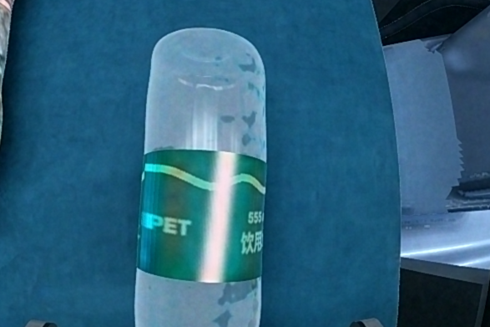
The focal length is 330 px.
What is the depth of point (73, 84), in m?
0.208
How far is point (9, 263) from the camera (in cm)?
18.7
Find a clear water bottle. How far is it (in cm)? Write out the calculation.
Location: (219, 117)
Edge pixels: (138, 229), (262, 234)
Size in the image = sqrt((262 - 138)^2 + (234 - 229)^2) = 124 px
True size: about 5.7 cm
Distance from the camera = focal length * true size / size in the image = 330 * 5.7 / 124 = 15.2 cm
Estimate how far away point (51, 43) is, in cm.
21.3
